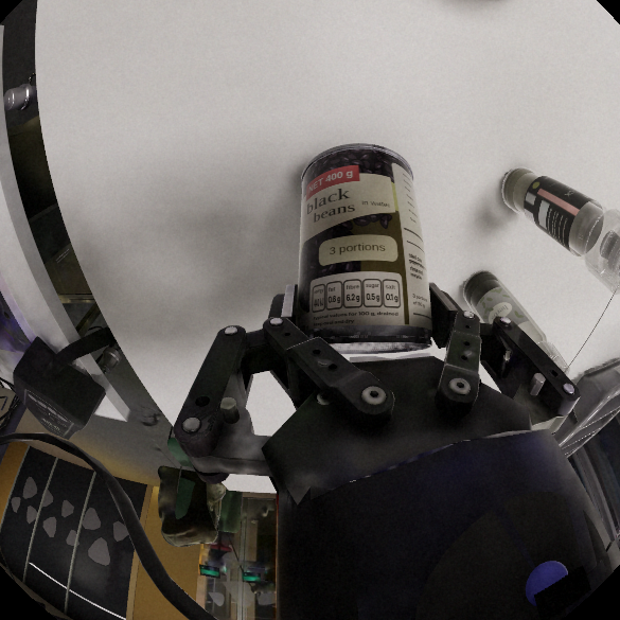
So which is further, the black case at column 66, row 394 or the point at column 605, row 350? The point at column 605, row 350.
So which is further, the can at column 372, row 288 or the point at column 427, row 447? The can at column 372, row 288.
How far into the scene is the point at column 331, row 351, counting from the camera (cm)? Roughly 9.2 centimeters.
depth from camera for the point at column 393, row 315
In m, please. Roughly 0.116 meters.
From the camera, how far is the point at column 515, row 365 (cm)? Roughly 9.5 centimeters.
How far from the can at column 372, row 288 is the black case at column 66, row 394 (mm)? Roughly 399 millimeters.
